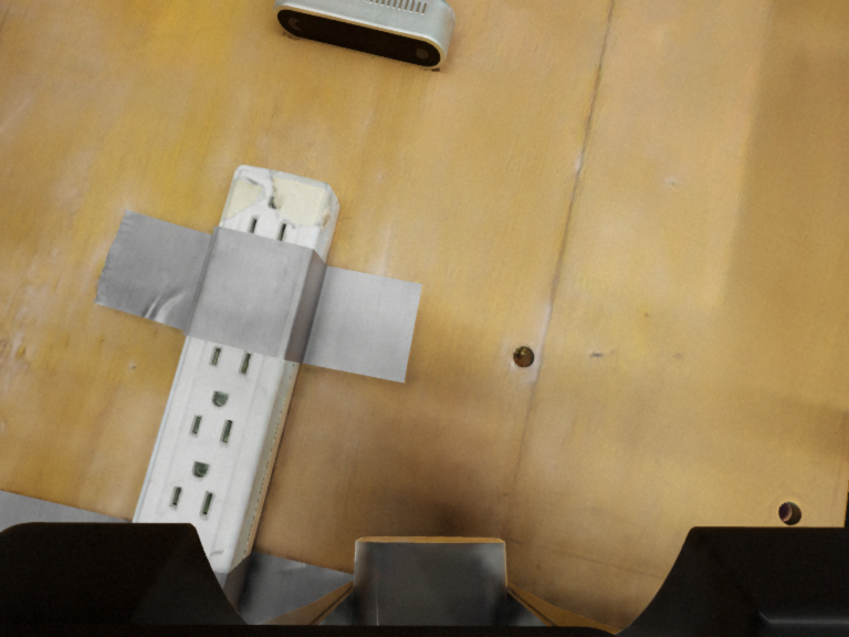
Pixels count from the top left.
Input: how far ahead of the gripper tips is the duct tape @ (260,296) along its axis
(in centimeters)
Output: 8.5
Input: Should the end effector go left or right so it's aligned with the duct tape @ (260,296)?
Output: left
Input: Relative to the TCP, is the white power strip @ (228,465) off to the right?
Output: No.
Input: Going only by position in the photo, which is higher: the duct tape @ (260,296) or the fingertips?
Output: The duct tape @ (260,296).
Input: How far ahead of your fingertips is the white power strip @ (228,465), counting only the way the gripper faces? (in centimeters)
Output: 5.3
